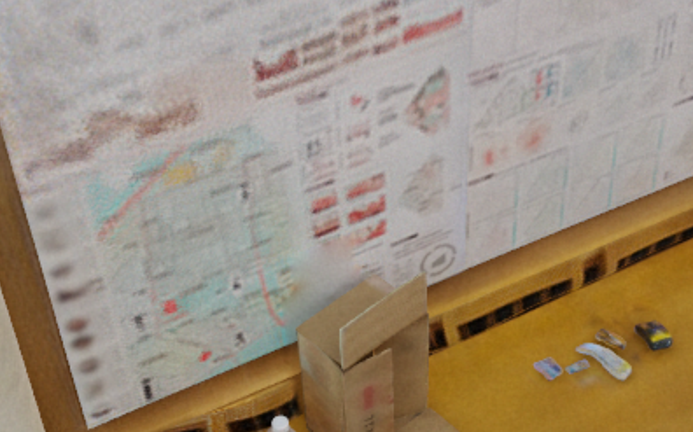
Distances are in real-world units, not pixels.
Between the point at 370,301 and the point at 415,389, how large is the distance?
9.59 inches

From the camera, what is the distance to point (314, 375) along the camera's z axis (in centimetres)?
230.5

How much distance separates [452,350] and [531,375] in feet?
0.578

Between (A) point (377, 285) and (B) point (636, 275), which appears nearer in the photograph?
(A) point (377, 285)

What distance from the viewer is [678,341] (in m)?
2.606

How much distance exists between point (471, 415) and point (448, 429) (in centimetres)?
7.4

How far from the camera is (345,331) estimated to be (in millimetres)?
2125

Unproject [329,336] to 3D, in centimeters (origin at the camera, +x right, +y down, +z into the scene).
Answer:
(-3.1, 22.6, 224.6)

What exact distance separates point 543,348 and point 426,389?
1.035ft

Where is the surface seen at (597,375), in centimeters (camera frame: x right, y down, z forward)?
(52.8, 33.5, 254.6)

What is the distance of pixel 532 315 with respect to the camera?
8.783 ft

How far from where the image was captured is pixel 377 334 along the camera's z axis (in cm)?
220.8

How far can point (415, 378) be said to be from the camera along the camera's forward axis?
95.07 inches

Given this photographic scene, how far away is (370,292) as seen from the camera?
7.625ft

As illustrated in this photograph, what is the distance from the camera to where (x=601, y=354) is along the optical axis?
8.432 ft
